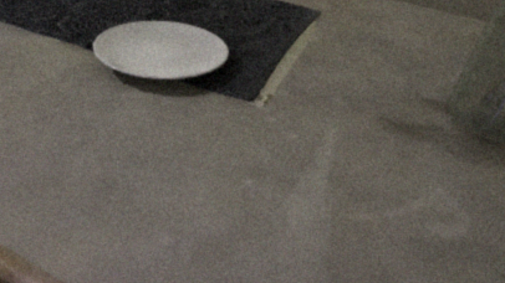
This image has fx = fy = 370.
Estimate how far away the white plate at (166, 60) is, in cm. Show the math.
Real span ≈ 13.8 cm
Opposite edges: (93, 50), (228, 50)
Apparent span = 228 - 93 = 135 px
Distance from the camera = focal length * real span / apparent span = 370 * 13.8 / 135 = 37.8 cm
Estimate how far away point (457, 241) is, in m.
0.24
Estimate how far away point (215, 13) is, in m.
0.54
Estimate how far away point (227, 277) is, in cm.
20.1
